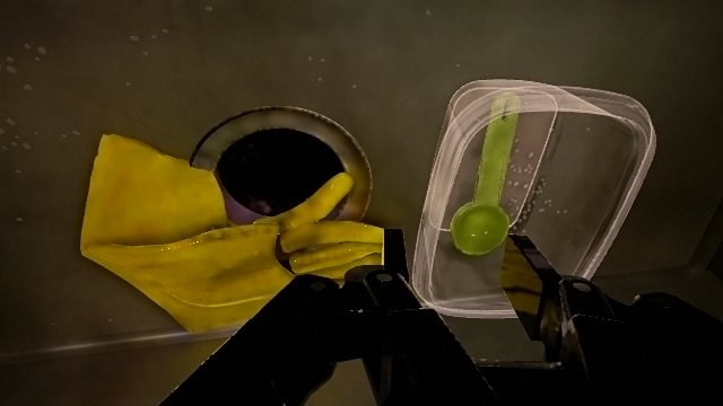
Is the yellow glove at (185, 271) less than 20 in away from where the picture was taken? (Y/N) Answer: Y
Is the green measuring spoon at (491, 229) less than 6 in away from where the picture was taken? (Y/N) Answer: N
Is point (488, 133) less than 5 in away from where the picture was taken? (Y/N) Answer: N
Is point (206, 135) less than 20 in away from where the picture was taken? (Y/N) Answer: Y
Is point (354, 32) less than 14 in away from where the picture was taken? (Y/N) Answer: Y
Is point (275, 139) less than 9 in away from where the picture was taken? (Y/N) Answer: N
